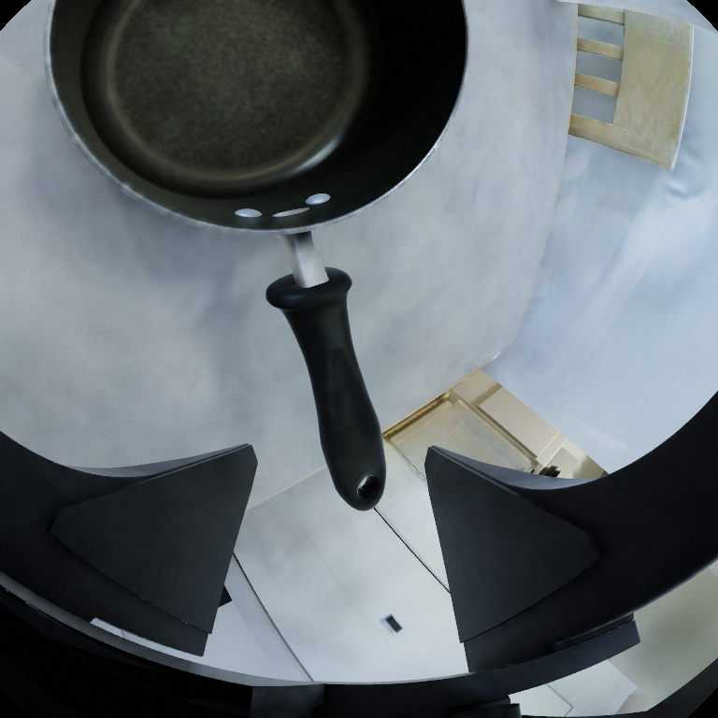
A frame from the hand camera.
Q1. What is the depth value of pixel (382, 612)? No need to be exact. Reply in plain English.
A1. In this image, the depth of pixel (382, 612) is roughly 128 centimeters.

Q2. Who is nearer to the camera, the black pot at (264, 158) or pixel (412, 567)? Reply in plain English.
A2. Of the two, the black pot at (264, 158) and pixel (412, 567), the one nearest the camera is the black pot at (264, 158).

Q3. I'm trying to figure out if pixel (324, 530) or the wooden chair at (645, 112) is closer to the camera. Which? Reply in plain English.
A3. Comparing pixel (324, 530) and the wooden chair at (645, 112), the smaller distance from the camera belongs to the wooden chair at (645, 112).

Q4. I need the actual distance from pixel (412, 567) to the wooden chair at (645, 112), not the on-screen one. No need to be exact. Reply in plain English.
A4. The segment joining pixel (412, 567) and the wooden chair at (645, 112) has a length of 183 centimeters.

